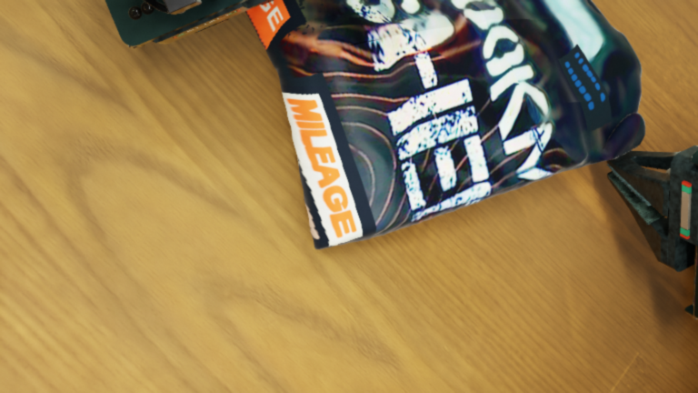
Please report the distance between the lens and pixel column 170, row 6. (Unit: metres) Format: JSON
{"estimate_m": 0.446}

Which is the closer of the two, pixel column 401, row 19 or pixel column 563, row 243? Format: JSON
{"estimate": "pixel column 401, row 19"}

Range to pixel column 423, row 50 in metres? Format: JSON
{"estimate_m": 0.587}

What's the depth of pixel column 626, row 163 in this frame in metres? Format: JSON
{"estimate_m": 0.657}

distance from camera to pixel column 623, row 90 in metres? Format: JSON
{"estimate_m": 0.660}

